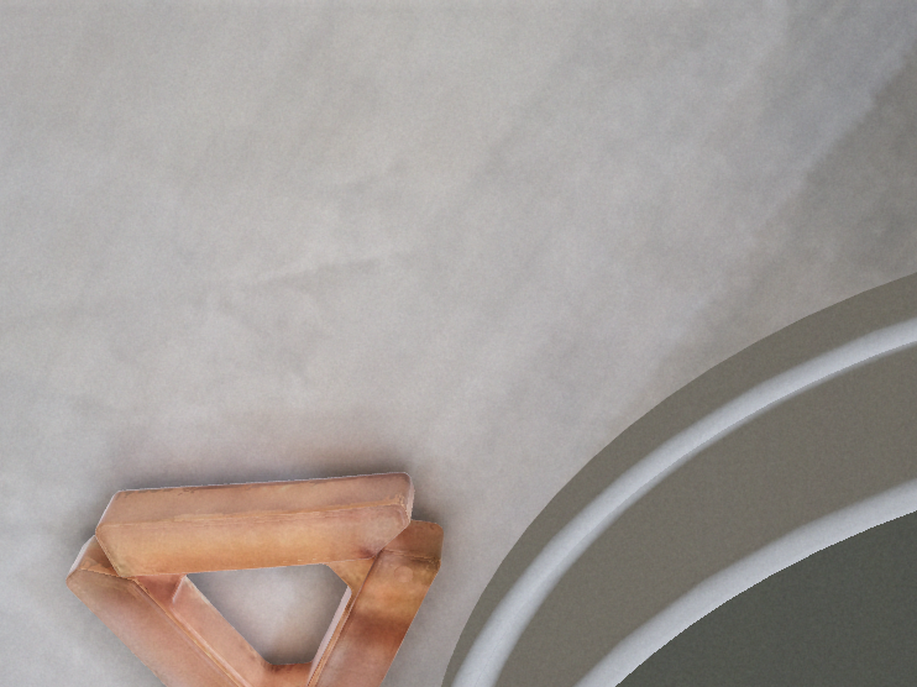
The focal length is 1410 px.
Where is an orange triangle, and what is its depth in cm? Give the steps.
Location: (366, 526)
Edge pixels: (110, 501), (395, 655)
Apparent span = √((395 - 110)² + (655 - 501)²) = 324 px
Physical span ≈ 7.5 cm
Distance from the camera = focal length × physical span / apparent span = 1410 × 7.5 / 324 = 32.6 cm
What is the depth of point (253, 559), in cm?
32.1
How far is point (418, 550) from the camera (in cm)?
32.3
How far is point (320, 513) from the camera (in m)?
0.315
